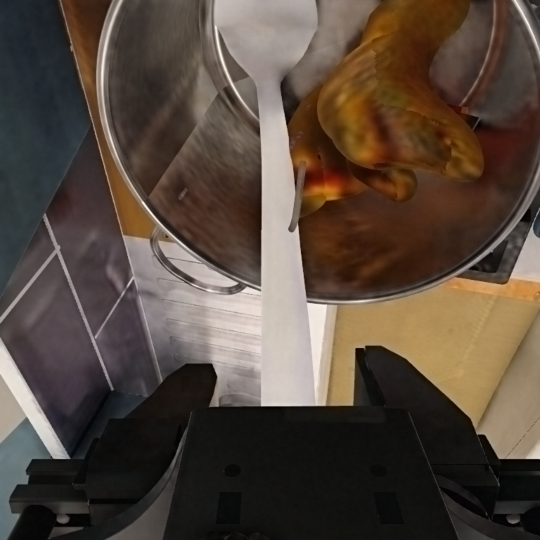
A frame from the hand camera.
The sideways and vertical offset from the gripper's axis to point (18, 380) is 10.9 cm to the left and 4.4 cm down.
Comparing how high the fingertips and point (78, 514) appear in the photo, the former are higher.
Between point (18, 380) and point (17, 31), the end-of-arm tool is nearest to point (17, 31).
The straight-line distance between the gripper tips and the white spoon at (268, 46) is 9.6 cm.
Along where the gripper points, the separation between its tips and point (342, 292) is 0.8 cm.
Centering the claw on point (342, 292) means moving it 1.5 cm to the right and 2.2 cm up.
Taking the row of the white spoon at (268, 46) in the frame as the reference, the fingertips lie below it.
